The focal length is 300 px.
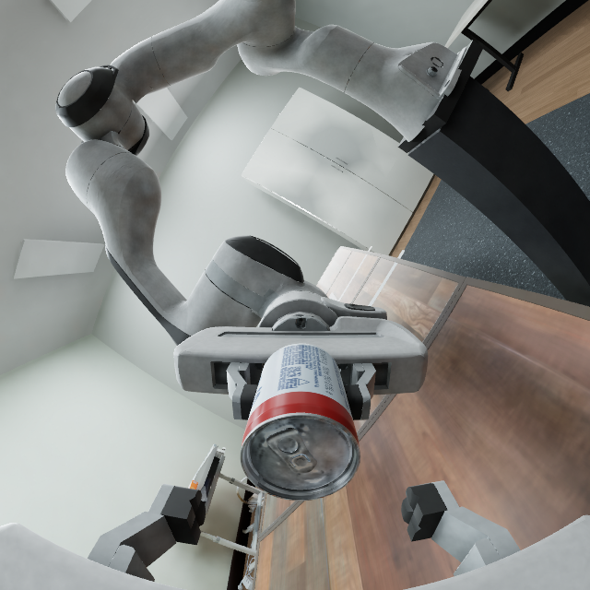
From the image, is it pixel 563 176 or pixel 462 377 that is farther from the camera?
pixel 563 176

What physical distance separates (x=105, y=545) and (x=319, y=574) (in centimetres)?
33.8

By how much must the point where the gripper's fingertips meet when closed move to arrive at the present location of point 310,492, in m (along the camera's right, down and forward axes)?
(0.004, 0.016, 0.027)

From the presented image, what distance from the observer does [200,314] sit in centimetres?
33.5

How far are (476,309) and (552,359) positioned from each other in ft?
0.453

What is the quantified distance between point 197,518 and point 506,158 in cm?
55.0

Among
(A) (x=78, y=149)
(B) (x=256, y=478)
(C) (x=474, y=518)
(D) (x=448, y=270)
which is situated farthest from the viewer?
(D) (x=448, y=270)

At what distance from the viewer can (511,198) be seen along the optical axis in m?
0.380

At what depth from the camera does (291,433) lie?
4.42 inches

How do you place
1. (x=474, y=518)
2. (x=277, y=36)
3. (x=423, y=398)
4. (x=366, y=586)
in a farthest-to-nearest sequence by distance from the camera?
(x=277, y=36) → (x=423, y=398) → (x=366, y=586) → (x=474, y=518)

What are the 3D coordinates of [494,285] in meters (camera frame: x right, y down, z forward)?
(0.227, -0.011, 0.286)

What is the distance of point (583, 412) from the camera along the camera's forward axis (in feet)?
0.393

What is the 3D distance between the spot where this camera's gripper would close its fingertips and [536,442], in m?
0.180

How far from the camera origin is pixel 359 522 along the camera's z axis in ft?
0.867

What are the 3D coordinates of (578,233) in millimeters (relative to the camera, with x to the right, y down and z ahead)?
(534, -116, 370)

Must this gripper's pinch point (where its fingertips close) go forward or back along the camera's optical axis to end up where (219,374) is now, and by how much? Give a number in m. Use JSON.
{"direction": "forward", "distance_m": 0.125}

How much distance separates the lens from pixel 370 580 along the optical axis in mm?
185

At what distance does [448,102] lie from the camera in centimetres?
32.9

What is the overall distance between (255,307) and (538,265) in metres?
0.622

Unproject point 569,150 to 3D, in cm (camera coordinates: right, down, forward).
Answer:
(139.2, -73.2, 91.8)

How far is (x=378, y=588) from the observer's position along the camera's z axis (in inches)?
6.68

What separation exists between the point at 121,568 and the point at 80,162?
0.472 m

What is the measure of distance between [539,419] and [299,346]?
0.626 feet

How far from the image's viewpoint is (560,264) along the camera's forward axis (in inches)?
16.66

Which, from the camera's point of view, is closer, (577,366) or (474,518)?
(474,518)

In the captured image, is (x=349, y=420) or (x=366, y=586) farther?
(x=366, y=586)

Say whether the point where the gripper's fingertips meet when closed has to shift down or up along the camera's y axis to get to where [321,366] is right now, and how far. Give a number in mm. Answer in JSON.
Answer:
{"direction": "up", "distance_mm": 40}
